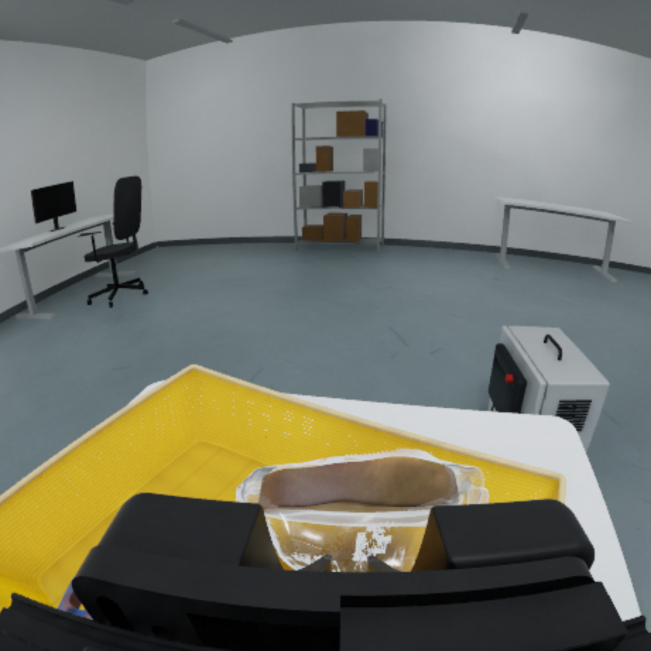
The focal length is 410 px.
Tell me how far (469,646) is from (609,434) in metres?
1.96

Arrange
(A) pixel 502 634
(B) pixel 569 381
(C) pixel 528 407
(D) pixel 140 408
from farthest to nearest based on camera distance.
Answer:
(C) pixel 528 407 > (B) pixel 569 381 > (D) pixel 140 408 > (A) pixel 502 634

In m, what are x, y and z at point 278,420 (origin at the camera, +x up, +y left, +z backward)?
(-0.093, 0.047, -0.400)

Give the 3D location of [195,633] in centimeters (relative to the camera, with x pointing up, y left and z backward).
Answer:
(-3.3, 1.5, -3.4)

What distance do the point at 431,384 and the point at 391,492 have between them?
1.89m

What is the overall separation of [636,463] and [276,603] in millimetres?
1856

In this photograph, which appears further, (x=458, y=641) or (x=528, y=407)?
(x=528, y=407)

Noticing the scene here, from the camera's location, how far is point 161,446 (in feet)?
1.32

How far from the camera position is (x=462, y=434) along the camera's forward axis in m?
0.44

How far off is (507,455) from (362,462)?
1.025ft

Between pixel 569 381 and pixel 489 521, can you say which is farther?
pixel 569 381

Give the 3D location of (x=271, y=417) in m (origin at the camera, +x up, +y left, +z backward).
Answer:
(-0.091, 0.055, -0.404)

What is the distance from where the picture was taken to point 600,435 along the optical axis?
4.833 feet

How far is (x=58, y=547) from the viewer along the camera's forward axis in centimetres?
28.0

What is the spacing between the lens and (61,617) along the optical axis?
0.109 ft

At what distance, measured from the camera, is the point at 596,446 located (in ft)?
4.62

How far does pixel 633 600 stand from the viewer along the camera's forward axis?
0.21 metres

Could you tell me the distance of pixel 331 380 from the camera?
80.89 inches

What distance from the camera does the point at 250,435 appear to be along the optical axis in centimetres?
41.4

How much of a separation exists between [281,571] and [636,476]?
178.3 centimetres

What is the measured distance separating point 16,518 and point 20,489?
2.7 centimetres

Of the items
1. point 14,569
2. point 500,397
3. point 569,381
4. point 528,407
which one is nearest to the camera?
point 14,569
